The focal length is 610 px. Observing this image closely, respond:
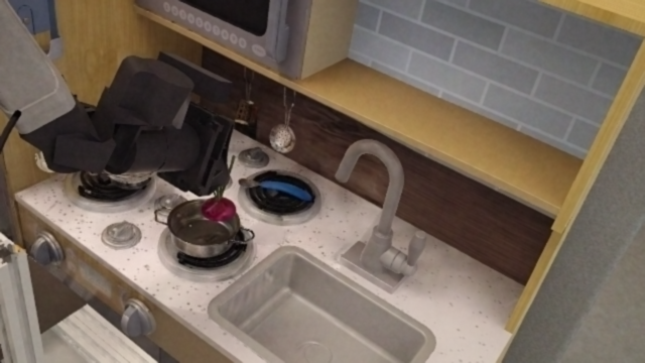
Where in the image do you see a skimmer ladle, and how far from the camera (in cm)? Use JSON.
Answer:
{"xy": [289, 147], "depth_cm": 98.9}

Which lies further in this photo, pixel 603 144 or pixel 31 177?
pixel 31 177

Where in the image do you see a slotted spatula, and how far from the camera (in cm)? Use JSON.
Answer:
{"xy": [241, 114], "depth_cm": 103.5}

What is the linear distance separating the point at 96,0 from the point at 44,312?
1.469 ft

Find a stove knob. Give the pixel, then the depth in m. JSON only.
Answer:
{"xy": [139, 322], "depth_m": 0.819}

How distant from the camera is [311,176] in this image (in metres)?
1.05

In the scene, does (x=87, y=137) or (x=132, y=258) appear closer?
(x=87, y=137)

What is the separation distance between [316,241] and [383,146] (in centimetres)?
20.9

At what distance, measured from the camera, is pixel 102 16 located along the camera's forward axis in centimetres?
88.4

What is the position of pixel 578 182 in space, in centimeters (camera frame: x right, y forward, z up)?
(26.6, 63.1, -0.1)

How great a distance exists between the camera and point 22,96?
53.2cm

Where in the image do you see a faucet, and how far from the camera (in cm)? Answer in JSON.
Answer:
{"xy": [396, 171], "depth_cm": 78.1}

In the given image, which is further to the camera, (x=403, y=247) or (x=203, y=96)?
(x=403, y=247)

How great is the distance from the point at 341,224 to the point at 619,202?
0.40 m

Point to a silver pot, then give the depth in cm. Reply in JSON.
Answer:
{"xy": [218, 240], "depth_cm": 85.6}

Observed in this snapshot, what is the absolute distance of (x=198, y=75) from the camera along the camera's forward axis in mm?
666

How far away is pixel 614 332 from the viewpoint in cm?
172.0

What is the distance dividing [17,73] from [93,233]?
38.0 cm

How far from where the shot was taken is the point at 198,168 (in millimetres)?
713

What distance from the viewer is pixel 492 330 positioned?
827 millimetres

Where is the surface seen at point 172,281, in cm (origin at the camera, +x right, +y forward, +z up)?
(-19.9, 80.8, -13.3)

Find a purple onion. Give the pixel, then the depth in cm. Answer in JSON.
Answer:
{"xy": [212, 209], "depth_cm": 81.4}

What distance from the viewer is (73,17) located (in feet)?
2.77
